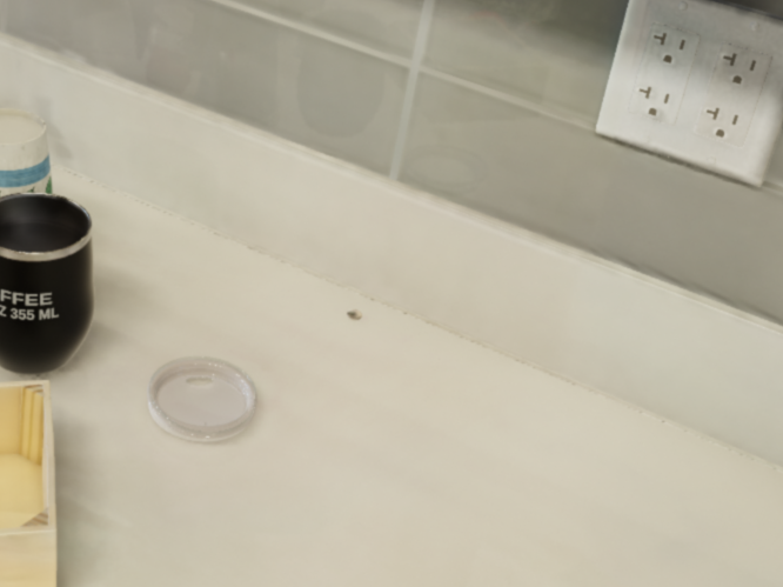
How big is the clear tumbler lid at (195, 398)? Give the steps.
Real span ≈ 7.8 cm
Endpoints: (148, 398), (257, 398)
Apparent span = 257 - 148 = 109 px
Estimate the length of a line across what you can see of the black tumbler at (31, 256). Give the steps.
Real span ≈ 13.2 cm
Endpoints: (31, 191), (31, 374)
Apparent span = 374 - 191 = 183 px
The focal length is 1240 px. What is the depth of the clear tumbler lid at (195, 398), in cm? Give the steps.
Distance = focal length · real span / apparent span = 1240 · 7.8 / 109 = 88.7 cm
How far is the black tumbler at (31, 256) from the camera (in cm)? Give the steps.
Distance = focal length · real span / apparent span = 1240 · 13.2 / 183 = 89.4 cm
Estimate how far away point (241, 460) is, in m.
0.85
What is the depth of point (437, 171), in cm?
96.7
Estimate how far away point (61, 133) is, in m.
1.14
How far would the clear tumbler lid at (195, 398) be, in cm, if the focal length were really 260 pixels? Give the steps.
Distance = focal length · real span / apparent span = 260 · 7.8 / 109 = 18.6 cm
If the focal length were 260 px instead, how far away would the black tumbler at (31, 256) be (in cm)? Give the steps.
Distance = focal length · real span / apparent span = 260 · 13.2 / 183 = 18.8 cm
